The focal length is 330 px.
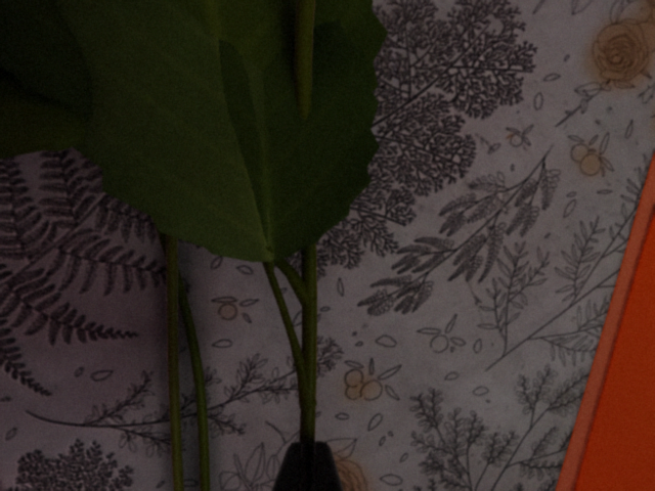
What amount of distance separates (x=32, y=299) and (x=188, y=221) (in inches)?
4.62

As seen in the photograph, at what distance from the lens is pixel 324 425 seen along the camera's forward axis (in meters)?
0.148

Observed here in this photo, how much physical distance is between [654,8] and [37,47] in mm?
233

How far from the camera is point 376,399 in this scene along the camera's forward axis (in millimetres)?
149

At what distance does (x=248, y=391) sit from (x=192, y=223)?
3.93 inches

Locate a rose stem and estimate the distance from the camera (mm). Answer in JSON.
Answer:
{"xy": [173, 244], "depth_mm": 134}

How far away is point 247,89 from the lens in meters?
0.083

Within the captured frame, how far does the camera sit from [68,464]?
5.60 inches

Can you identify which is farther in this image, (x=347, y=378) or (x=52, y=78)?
(x=347, y=378)

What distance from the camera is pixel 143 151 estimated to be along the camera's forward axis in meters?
0.070

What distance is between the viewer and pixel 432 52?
0.482 feet

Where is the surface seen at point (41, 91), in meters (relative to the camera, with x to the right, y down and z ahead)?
(-0.054, -0.029, 0.064)

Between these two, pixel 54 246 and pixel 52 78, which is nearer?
pixel 52 78

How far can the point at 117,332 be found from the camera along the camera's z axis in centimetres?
14.2

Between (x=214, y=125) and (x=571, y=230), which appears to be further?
(x=571, y=230)

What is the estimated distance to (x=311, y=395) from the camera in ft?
0.294

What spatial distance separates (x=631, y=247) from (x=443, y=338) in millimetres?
97

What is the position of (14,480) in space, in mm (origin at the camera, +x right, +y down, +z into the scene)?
(-132, 99, 141)
